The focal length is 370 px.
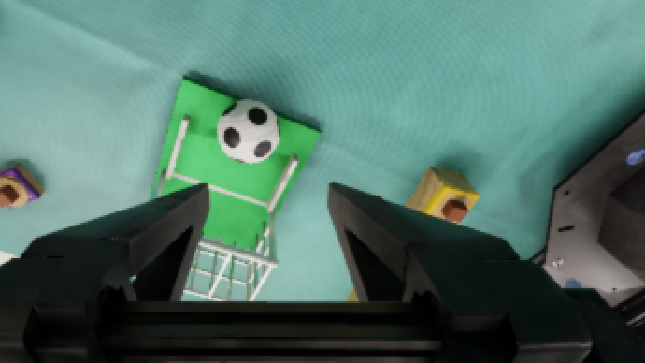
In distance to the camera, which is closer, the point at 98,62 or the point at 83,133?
the point at 98,62

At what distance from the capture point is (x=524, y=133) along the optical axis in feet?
1.06

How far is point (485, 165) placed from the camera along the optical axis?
0.33 meters

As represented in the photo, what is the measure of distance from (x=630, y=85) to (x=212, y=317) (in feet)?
1.15

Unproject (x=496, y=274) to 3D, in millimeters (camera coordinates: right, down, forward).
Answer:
(36, 20, 86)

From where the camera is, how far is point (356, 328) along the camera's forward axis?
0.264 feet

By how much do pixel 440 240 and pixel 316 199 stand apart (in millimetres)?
239

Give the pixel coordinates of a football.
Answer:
[253,130]

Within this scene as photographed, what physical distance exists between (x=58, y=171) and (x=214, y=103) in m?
0.15

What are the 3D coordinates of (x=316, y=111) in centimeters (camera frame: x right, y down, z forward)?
(-0.7, -5.3, 28.6)

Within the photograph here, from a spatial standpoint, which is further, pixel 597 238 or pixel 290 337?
pixel 597 238

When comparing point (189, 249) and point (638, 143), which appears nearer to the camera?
point (189, 249)

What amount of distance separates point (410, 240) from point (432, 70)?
218 mm

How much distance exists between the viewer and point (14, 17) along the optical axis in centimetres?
21.9

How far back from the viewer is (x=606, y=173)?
316mm

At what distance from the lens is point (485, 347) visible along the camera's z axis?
78 millimetres

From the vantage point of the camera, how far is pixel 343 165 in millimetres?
316

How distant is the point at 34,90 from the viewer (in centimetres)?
24.4
